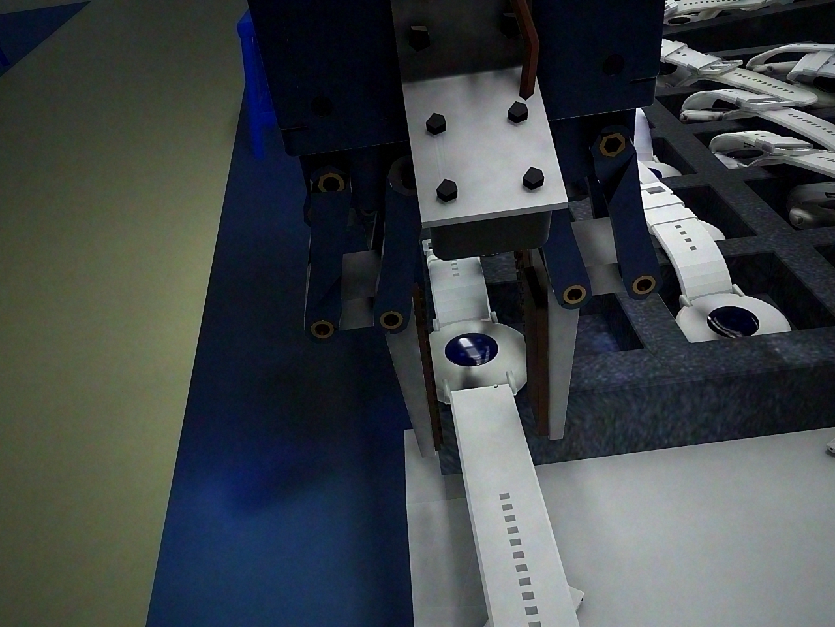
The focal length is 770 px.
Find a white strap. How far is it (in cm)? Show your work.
Location: (515, 498)
Edge pixels: (470, 517), (544, 503)
Span in the image = √((544 - 470)² + (517 - 503)²) = 75 px
Actual span ≈ 2.1 cm
Depth = focal length × actual span / span in the image = 770 × 2.1 / 75 = 21.6 cm
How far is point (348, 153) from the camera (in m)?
0.18
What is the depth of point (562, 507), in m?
0.27
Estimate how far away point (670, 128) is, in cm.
47.7
